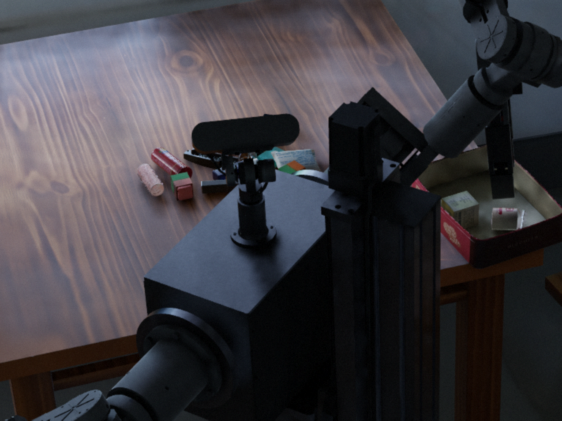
Operator: How far away does the pink hair roller at (150, 175) sit from the point where this was shot (metres)?
Robot: 3.4 m.
Operator: Give the depth of pixel (339, 245) relative to the camera. (Unit: metres)
Robot: 2.5 m.
Operator: Is it pixel (400, 192) or the red candy tube at (172, 166) that's farther from the camera?
Robot: The red candy tube at (172, 166).
Operator: Is pixel (445, 226) at a shallower depth than pixel (436, 313)? (yes/no)
Robot: No.
